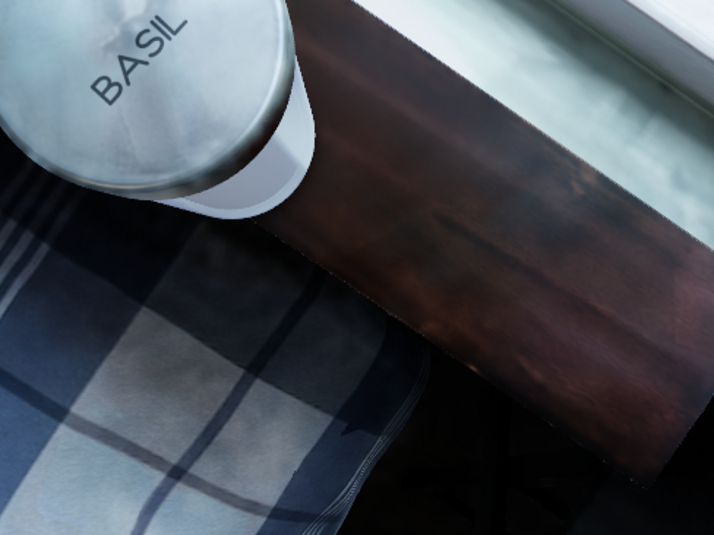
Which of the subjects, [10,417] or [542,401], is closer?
[542,401]

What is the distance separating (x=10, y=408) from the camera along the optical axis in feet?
1.32

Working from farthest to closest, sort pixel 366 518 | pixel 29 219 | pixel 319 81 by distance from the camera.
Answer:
pixel 366 518
pixel 29 219
pixel 319 81

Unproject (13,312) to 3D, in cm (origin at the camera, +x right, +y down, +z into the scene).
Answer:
(-19.5, 2.5, 40.1)

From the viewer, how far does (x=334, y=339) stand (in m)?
0.46

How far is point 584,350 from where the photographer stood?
18.8 centimetres

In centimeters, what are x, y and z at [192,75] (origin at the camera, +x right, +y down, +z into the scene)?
(-2.3, -2.6, 9.6)

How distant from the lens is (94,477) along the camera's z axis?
420 mm

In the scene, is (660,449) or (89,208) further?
(89,208)

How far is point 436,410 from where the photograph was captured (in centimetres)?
112.2

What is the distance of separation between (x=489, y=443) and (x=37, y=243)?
0.57 m

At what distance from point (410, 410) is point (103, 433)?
25.3 cm

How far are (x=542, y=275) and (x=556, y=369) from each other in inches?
1.00

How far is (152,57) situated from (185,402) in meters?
0.36

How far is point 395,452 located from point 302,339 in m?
0.73

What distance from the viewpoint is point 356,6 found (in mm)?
186

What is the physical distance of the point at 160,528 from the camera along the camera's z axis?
0.45 meters

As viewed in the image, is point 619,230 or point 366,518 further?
point 366,518

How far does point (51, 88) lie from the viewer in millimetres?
96

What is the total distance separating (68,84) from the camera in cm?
9.6

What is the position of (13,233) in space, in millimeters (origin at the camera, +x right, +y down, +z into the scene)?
(-195, -19, 399)

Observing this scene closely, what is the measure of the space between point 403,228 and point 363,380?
1.027 feet

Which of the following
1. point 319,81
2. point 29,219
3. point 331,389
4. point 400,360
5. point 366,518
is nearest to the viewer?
point 319,81
